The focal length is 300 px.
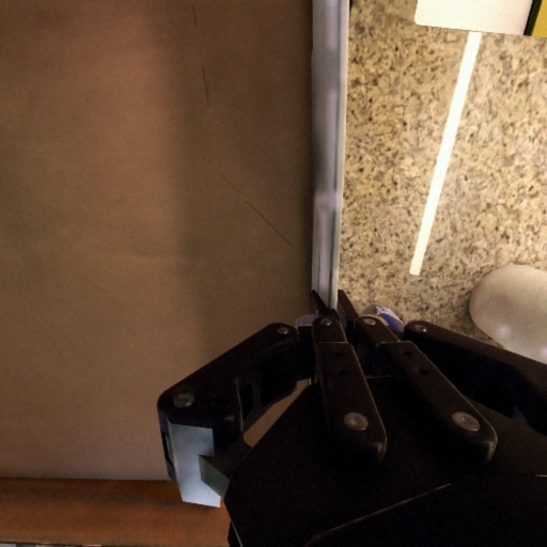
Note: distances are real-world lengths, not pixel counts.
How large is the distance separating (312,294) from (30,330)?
0.181 metres

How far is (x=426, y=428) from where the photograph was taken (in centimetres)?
7.6

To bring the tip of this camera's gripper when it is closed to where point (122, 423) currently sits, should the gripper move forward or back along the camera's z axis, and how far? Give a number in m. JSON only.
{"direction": "forward", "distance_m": 0.046}

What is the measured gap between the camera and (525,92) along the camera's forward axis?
43.1 centimetres

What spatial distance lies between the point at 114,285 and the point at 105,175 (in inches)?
2.48

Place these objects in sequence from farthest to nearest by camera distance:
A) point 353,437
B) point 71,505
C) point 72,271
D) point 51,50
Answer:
point 71,505 > point 72,271 > point 51,50 > point 353,437

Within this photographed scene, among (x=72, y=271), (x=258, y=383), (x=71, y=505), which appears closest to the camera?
(x=258, y=383)

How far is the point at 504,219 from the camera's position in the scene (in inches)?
19.00

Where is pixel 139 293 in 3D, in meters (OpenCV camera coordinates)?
(-0.081, 0.012, 0.184)

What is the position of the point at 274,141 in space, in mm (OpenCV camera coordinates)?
(0, -67, 154)

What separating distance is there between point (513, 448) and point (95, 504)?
0.888ft

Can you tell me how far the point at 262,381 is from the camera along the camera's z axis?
0.398 ft

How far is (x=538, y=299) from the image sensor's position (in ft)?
1.327

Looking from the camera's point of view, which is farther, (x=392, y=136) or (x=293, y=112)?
(x=392, y=136)

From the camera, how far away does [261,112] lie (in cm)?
15.0

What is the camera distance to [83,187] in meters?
0.164

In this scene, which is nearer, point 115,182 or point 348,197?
point 115,182

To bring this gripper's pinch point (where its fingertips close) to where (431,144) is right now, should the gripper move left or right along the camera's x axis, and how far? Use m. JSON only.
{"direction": "right", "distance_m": 0.205}

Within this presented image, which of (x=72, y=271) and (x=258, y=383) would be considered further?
(x=72, y=271)

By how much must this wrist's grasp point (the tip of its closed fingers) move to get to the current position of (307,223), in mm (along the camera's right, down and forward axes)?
(-11, -45, -4)

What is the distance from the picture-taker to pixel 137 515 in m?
0.215

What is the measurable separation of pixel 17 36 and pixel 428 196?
492 mm

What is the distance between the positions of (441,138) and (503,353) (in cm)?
45.1

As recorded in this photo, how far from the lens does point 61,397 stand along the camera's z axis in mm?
212

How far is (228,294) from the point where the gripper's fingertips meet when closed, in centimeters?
5.8

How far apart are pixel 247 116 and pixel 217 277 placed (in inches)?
3.42

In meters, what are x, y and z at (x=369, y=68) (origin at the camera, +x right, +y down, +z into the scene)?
(0.134, -0.287, 0.428)
